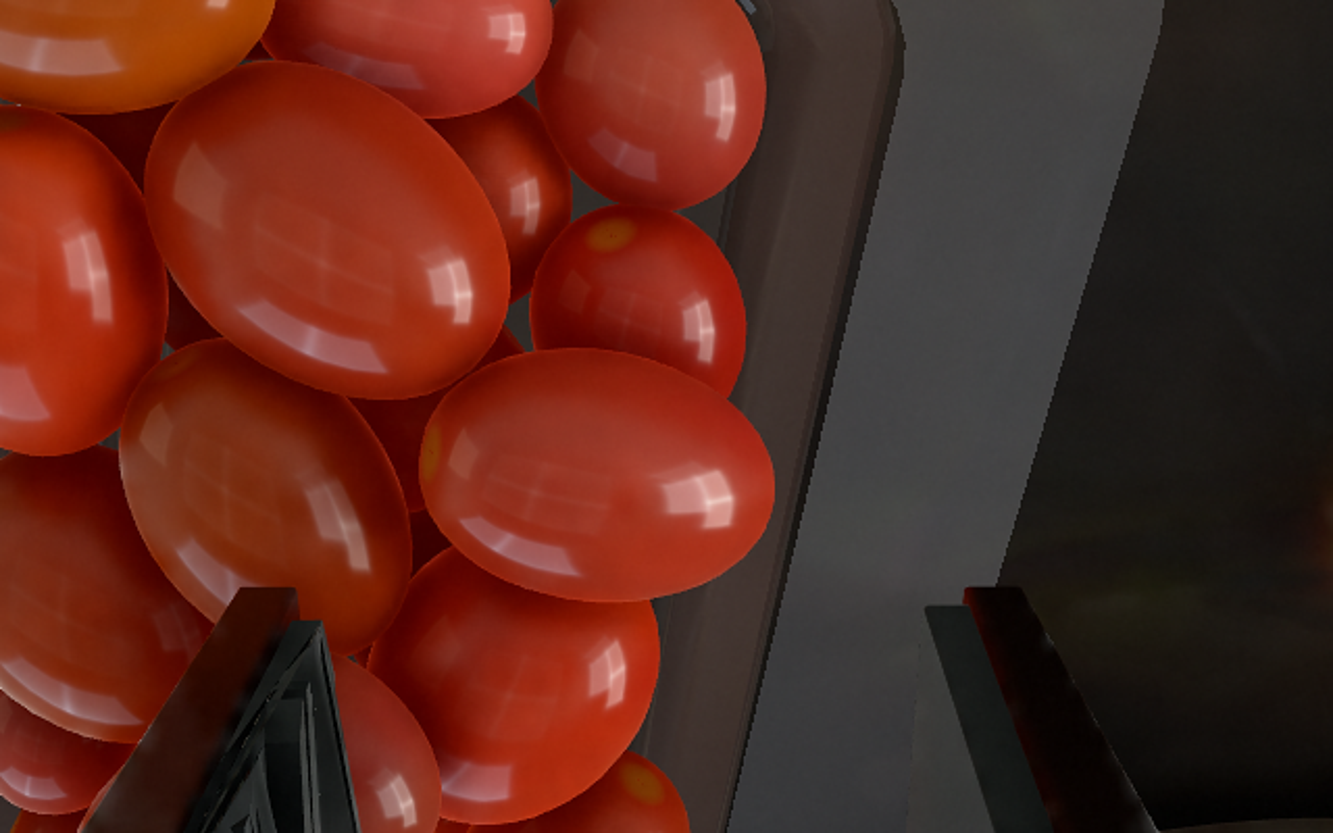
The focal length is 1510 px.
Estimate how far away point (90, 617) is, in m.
0.136
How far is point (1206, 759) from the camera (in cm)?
19.2
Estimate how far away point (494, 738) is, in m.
0.136
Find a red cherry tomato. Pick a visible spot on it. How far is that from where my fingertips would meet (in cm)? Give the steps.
Where the fingertips would meet: at (631, 718), depth ≈ 10.5 cm
Red cherry tomato: at (407, 238), depth ≈ 12.0 cm
Forward = object depth - fingertip depth = 12.0 - 10.5 = 1.5 cm
Right of the fingertips ≈ -1.8 cm
Down from the fingertips ≈ -3.5 cm
Distance = √(forward² + right² + down²) = √(1.5² + (-1.8)² + (-3.5)²) = 4.2 cm
